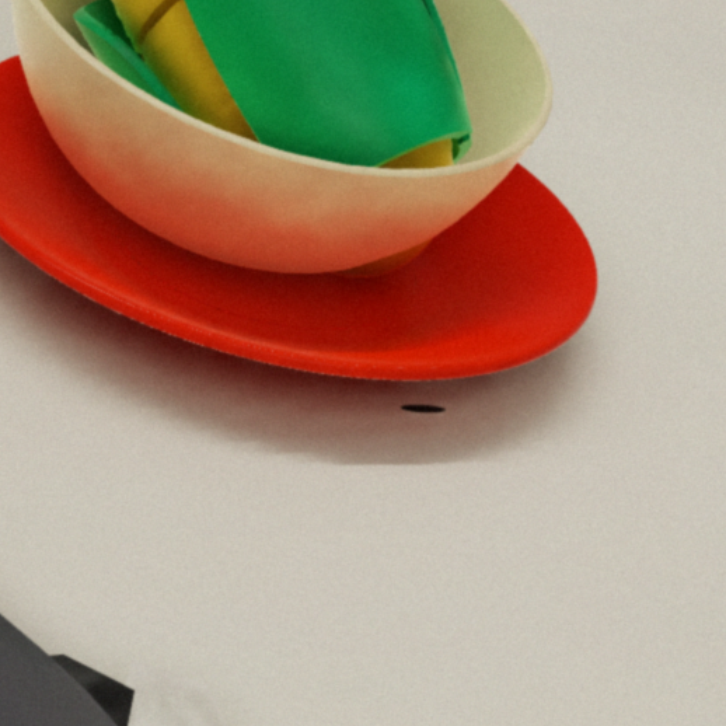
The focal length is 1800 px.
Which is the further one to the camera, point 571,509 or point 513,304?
point 513,304

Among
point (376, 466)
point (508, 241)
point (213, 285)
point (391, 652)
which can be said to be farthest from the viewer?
point (508, 241)

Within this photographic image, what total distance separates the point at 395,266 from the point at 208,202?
0.117 ft

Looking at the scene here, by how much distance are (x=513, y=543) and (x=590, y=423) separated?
0.036 m

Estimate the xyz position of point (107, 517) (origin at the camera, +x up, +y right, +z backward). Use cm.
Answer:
(-1.8, -2.9, -20.5)

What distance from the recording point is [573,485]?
0.779 ft

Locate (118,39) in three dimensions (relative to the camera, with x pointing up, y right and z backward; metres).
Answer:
(0.046, -0.035, -0.257)

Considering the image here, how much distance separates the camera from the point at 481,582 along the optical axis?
21.4 centimetres

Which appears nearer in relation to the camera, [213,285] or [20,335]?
[20,335]

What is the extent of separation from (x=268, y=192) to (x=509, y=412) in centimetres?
4.6

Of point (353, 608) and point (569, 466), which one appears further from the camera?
point (569, 466)

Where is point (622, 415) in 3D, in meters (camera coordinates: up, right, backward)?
(-0.008, 0.037, -0.257)

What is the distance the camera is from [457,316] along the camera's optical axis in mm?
261

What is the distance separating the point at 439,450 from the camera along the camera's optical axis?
9.29 inches

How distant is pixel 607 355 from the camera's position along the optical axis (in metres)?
0.271

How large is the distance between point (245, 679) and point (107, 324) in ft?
0.225

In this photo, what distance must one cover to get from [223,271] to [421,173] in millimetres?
35

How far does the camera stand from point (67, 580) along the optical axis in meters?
0.194

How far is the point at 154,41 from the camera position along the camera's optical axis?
258mm

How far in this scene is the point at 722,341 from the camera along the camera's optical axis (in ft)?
0.938

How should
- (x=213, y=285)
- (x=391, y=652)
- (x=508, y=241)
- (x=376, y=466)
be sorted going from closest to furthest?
1. (x=391, y=652)
2. (x=376, y=466)
3. (x=213, y=285)
4. (x=508, y=241)

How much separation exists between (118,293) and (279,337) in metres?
0.028

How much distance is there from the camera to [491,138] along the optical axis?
0.278m
